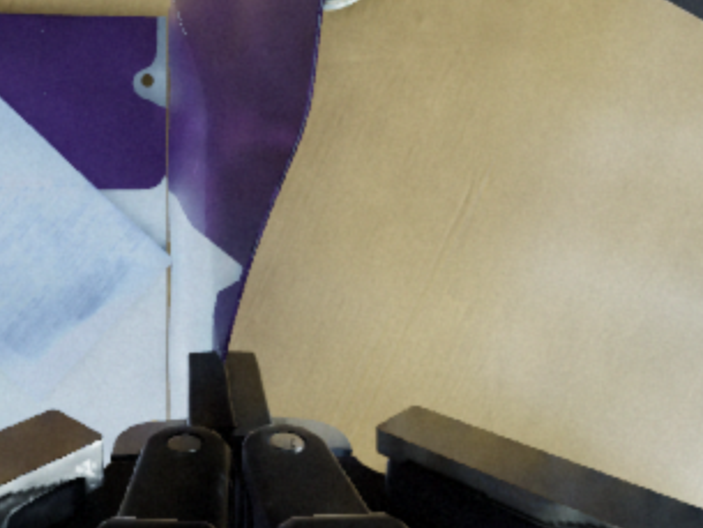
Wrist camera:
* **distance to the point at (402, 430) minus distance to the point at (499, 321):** -351mm.
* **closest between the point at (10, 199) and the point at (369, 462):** The point at (10, 199).
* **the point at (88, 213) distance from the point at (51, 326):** 73mm.
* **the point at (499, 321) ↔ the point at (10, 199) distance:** 330mm.
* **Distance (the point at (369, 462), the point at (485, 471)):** 362mm.
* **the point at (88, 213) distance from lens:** 301mm.
